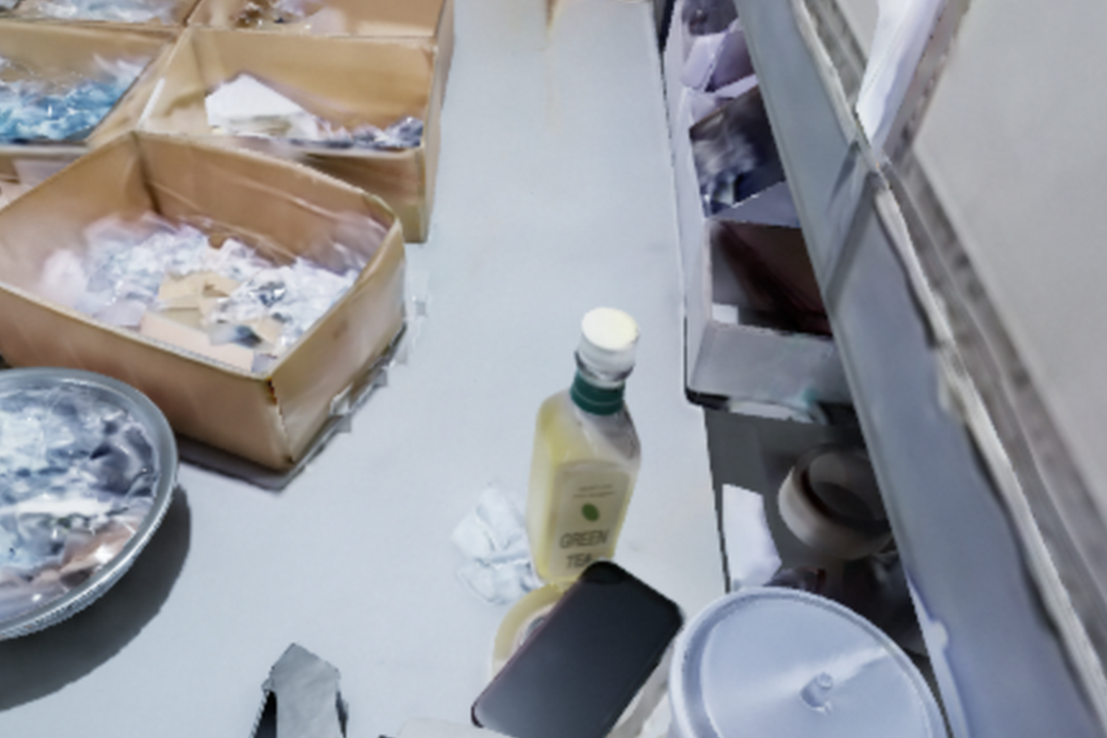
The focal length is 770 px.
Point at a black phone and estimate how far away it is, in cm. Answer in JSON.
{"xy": [577, 675], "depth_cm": 52.9}
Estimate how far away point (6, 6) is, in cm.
110.9
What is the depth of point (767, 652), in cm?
31.6
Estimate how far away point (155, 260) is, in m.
0.804
